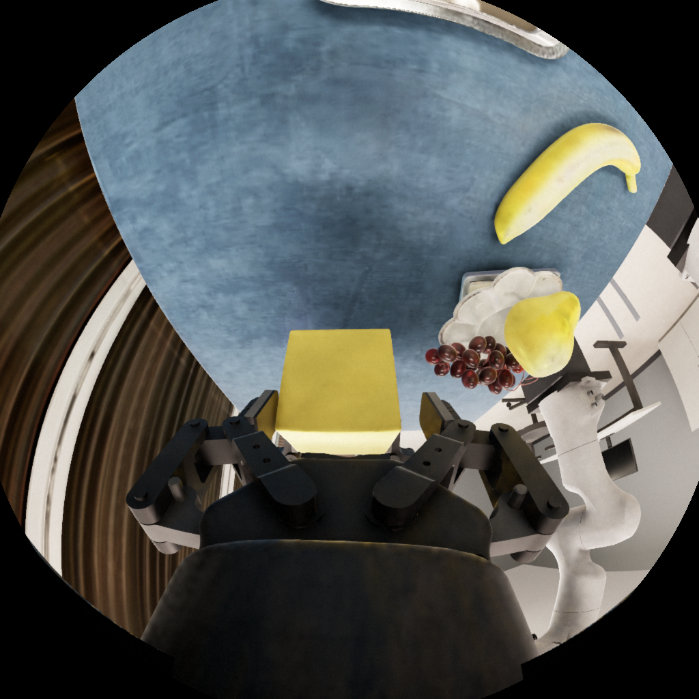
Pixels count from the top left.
the yellow banana @ (522,199)-to-dark red grapes @ (501,373) depth gap: 114 millimeters
line length the yellow banana @ (522,199) to the yellow cube @ (350,377): 184 millimeters
the yellow cube @ (350,377) depth estimate: 151 millimeters
straight-line distance the yellow pear @ (548,321) to the dark red grapes @ (501,373): 102 millimeters
